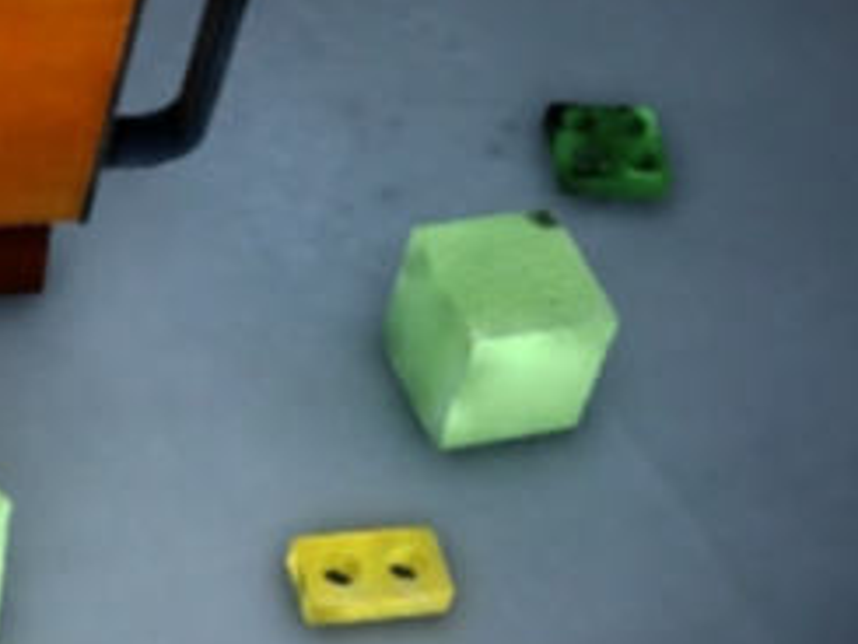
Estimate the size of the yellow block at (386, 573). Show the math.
Actual size ≈ 4.6 cm
Edges: (294, 582), (444, 568)
Apparent size = √((444 − 294)² + (582 − 568)²) = 151 px
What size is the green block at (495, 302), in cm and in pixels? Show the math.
Actual size ≈ 7.1 cm
Edges: (481, 217), (518, 437)
Apparent size = √((518 − 481)² + (437 − 217)²) = 223 px
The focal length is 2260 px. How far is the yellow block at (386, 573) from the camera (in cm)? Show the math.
Distance from the camera = focal length × actual size ÷ apparent size = 2260 × 4.6 ÷ 151 = 68.8 cm
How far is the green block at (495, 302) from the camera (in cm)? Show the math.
Distance from the camera = focal length × actual size ÷ apparent size = 2260 × 7.1 ÷ 223 = 72.0 cm
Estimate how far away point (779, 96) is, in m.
0.86
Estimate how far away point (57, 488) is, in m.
0.69
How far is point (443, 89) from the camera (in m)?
0.83
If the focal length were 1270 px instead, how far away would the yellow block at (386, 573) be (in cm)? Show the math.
Distance from the camera = focal length × actual size ÷ apparent size = 1270 × 4.6 ÷ 151 = 38.7 cm
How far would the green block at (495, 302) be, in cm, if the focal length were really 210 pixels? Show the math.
Distance from the camera = focal length × actual size ÷ apparent size = 210 × 7.1 ÷ 223 = 6.7 cm
